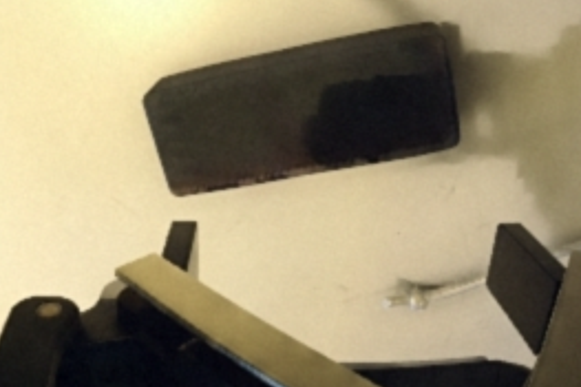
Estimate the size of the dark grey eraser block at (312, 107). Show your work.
True span ≈ 12.4 cm
Opposite edges: (152, 135), (454, 83)
Span in the image = √((454 - 152)² + (135 - 83)²) = 306 px
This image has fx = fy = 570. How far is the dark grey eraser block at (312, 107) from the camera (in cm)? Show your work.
Depth = focal length · true span / span in the image = 570 · 12.4 / 306 = 23.1 cm
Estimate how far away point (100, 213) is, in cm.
29.6
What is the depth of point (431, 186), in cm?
25.7
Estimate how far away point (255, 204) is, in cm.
27.8
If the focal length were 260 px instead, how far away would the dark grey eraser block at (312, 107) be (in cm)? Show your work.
Depth = focal length · true span / span in the image = 260 · 12.4 / 306 = 10.5 cm
